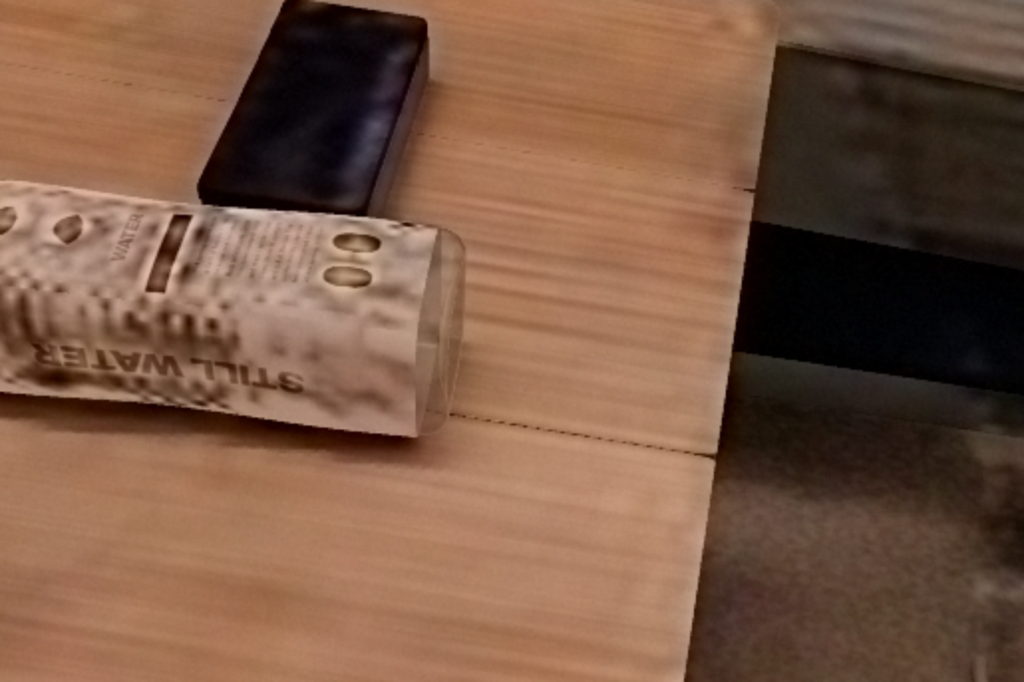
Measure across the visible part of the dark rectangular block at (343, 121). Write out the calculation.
True size ≈ 6.5 cm
Endpoints: (242, 88), (407, 142)
Size in the image = √((407 - 242)² + (142 - 88)²) = 174 px
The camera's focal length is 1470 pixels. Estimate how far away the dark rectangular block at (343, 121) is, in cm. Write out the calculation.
Distance = focal length × true size / size in the image = 1470 × 6.5 / 174 = 54.9 cm
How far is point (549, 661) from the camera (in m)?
0.441
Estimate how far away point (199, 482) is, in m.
0.469
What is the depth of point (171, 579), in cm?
44.3
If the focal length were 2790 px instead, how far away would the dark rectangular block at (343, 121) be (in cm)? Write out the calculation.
Distance = focal length × true size / size in the image = 2790 × 6.5 / 174 = 104.2 cm
